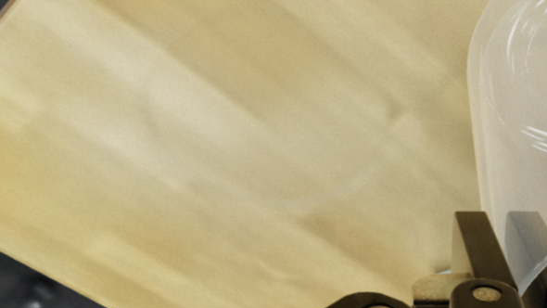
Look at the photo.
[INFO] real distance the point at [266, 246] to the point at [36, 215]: 12.1 centimeters
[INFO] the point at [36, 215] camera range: 40.4 centimeters
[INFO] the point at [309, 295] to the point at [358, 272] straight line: 3.6 centimeters
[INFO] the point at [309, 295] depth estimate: 42.7 centimeters
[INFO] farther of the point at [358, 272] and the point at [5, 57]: The point at [358, 272]
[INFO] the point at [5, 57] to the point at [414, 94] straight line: 17.7 centimeters
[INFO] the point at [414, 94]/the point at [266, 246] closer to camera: The point at [414, 94]
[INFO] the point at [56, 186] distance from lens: 38.6 centimeters
